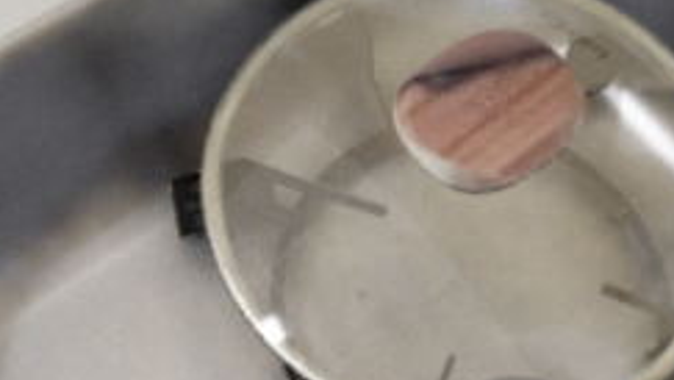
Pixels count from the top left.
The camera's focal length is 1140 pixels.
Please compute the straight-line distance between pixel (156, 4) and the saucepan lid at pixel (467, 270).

139 millimetres

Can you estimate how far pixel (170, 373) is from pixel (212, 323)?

25 millimetres

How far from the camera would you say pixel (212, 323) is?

434 millimetres

